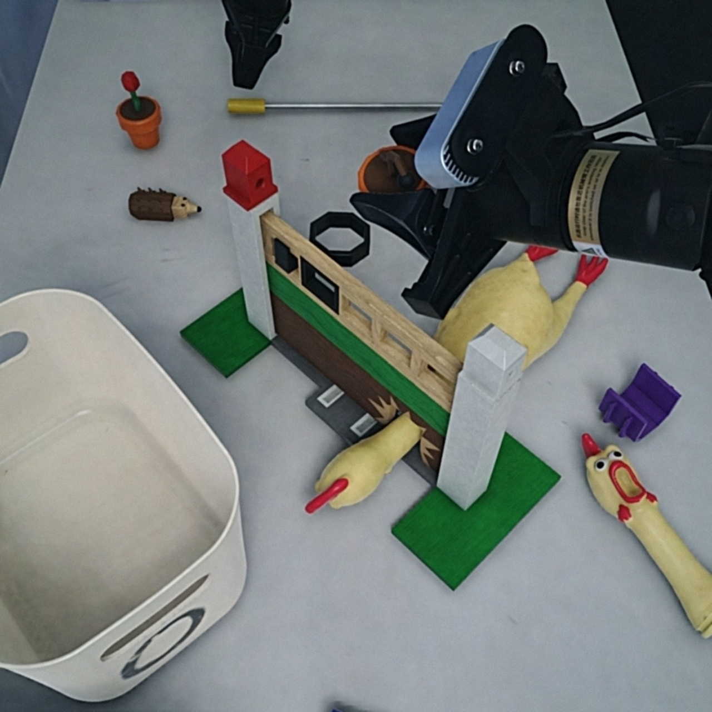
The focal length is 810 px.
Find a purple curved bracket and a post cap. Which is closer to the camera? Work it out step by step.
Purple curved bracket: pixel (625, 409), depth: about 64.6 cm
Post cap: pixel (248, 171), depth: about 56.4 cm
Depths: 56.4 < 64.6
Answer: post cap
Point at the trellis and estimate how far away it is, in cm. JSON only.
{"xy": [335, 273], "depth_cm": 57.8}
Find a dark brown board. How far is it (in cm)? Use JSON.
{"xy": [434, 446], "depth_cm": 62.2}
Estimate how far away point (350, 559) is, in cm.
61.9
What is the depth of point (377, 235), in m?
0.808
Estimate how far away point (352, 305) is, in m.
0.758
